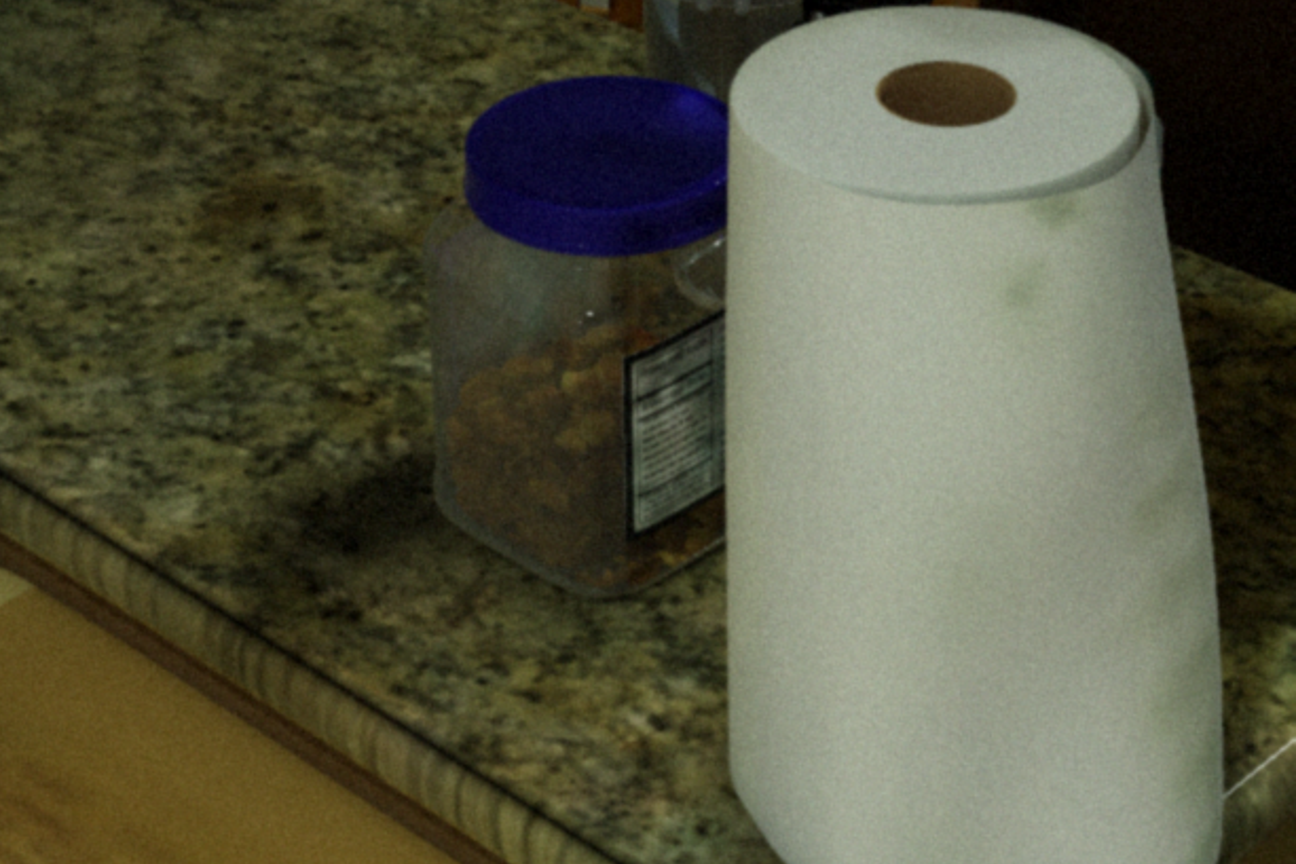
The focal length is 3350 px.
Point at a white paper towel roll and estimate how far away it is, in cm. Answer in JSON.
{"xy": [958, 615], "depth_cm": 110.4}
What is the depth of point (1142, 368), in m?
1.081
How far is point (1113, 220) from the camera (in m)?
1.054
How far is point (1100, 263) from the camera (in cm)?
105.5
